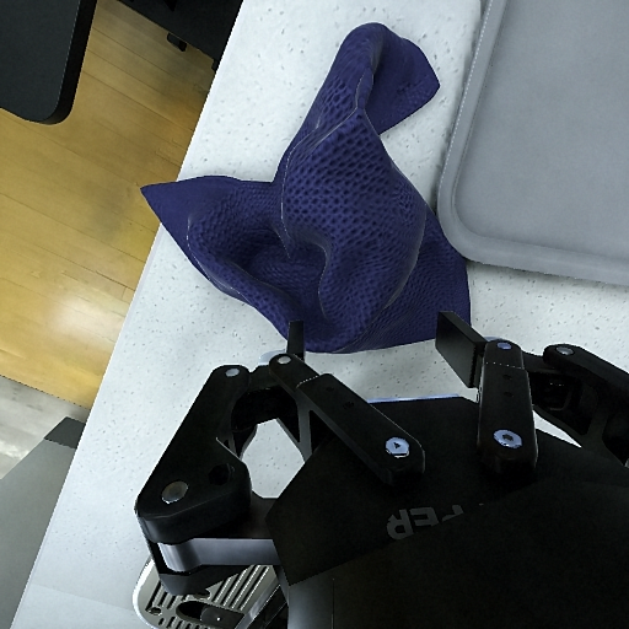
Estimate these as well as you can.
| estimated depth of the drip tray located at [259, 607] | 15 inches |
| estimated depth of the navy blue towel located at [315, 262] | 10 inches |
| estimated depth of the point at [108, 589] | 17 inches |
| estimated depth of the point at [192, 359] | 12 inches |
